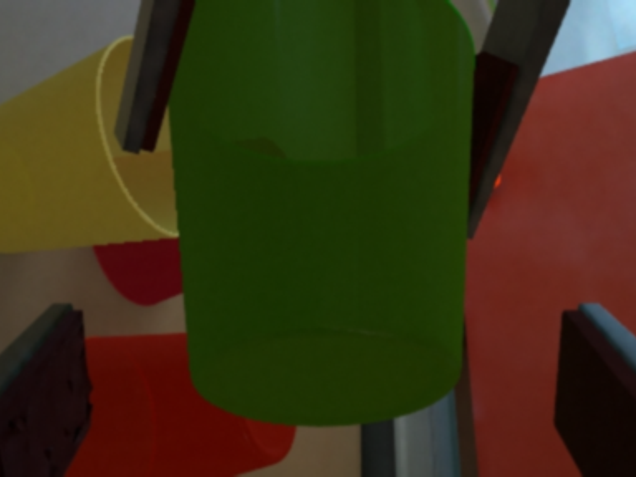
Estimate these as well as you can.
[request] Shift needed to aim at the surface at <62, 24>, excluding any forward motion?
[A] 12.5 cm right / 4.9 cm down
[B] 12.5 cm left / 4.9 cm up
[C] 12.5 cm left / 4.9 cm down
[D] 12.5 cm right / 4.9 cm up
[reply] [B] 12.5 cm left / 4.9 cm up
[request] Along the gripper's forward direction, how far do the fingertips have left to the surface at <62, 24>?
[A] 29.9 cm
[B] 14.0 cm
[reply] [A] 29.9 cm
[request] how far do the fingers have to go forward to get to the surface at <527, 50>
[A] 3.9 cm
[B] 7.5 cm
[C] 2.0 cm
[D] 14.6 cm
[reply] [B] 7.5 cm
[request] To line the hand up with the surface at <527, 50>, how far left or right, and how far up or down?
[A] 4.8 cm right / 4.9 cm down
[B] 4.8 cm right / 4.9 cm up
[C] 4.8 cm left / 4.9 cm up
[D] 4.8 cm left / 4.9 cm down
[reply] [B] 4.8 cm right / 4.9 cm up
